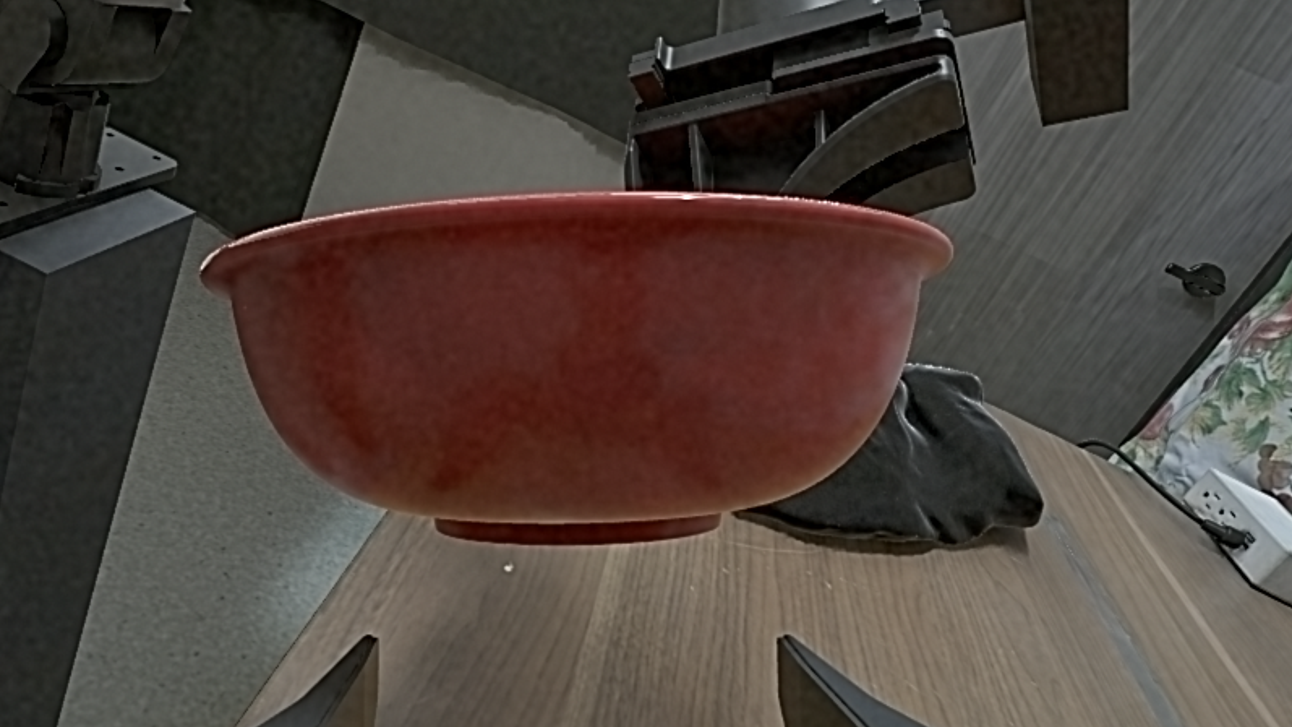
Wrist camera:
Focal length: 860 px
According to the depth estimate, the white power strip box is 74 cm from the camera.
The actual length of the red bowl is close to 12 cm.
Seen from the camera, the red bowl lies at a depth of 14 cm.
